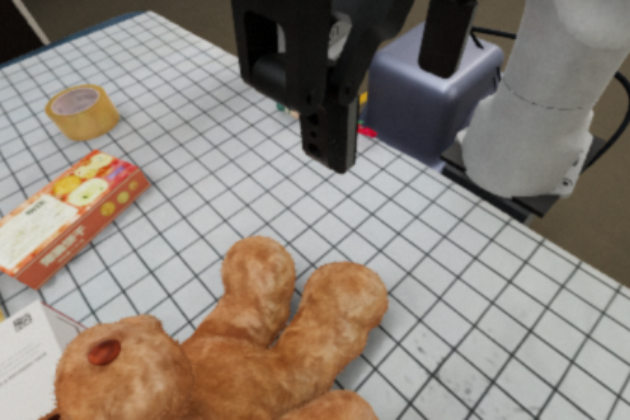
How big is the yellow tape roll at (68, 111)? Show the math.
Actual span ≈ 9.8 cm
Edge pixels: (59, 128), (108, 95)
Span in pixels = sqrt((108 - 59)^2 + (128 - 95)^2) = 59 px
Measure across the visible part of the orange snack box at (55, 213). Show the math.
Actual span ≈ 10.4 cm
Edge pixels: (39, 191), (82, 249)
Span in pixels = sqrt((82 - 39)^2 + (249 - 191)^2) = 72 px
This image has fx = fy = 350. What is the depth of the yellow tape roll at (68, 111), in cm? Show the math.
Depth = focal length * actual span / span in pixels = 350 * 9.8 / 59 = 58.1 cm
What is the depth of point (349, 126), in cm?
12.9
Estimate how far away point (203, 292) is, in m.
0.434
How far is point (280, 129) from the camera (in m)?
0.609
